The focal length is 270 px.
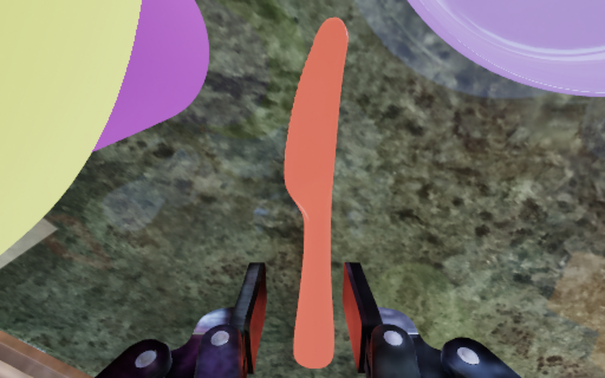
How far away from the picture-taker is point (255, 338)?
0.324ft

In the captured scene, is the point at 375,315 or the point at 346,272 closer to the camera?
the point at 375,315

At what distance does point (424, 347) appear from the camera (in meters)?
0.08

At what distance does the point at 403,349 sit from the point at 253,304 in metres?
0.05

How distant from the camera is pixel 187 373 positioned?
0.07 meters

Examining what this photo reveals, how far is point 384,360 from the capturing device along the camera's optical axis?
0.237 ft

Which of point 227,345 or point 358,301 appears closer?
point 227,345

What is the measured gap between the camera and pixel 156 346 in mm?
76

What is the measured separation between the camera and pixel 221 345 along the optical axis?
7.7 cm

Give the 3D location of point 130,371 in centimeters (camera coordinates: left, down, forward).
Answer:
(4.4, 4.7, 6.9)

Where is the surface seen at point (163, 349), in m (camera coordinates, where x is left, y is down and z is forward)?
(0.039, 0.045, 0.076)

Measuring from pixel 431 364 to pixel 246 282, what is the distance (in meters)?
0.07

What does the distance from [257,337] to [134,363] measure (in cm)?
4.1

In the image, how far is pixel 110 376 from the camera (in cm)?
6.8

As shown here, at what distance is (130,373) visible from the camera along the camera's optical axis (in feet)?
0.23

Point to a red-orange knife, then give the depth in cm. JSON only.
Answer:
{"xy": [313, 174], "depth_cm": 12.1}

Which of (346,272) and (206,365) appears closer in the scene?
(206,365)
